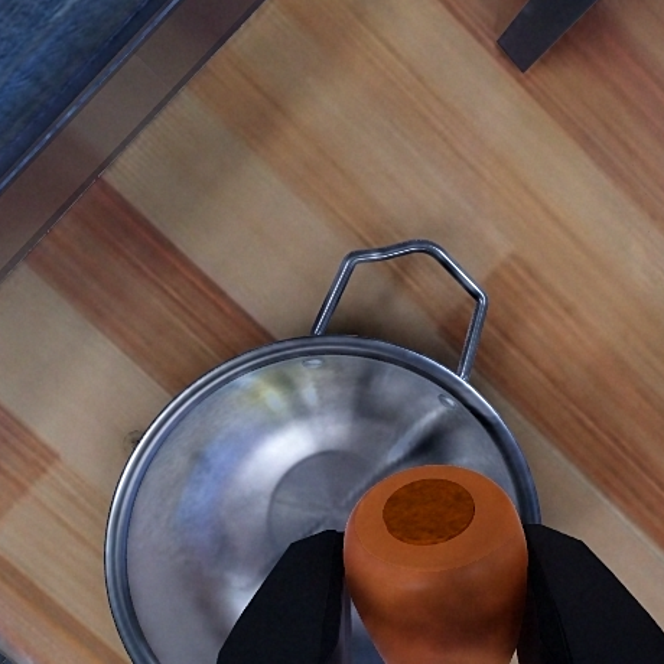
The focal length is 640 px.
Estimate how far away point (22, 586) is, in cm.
16.9
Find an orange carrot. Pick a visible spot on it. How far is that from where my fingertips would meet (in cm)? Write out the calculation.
Where the fingertips would meet: at (432, 573), depth ≈ 12.8 cm
Orange carrot: at (416, 560), depth ≈ 10.1 cm
Ahead = object depth - fingertip depth = 10.1 - 12.8 = -2.7 cm
Right of the fingertips ≈ -0.4 cm
Down from the fingertips ≈ -1.3 cm
Distance = √(ahead² + right² + down²) = √((-2.7)² + (-0.4)² + (-1.3)²) = 3.0 cm
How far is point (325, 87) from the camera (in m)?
0.16
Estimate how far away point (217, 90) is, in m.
0.16
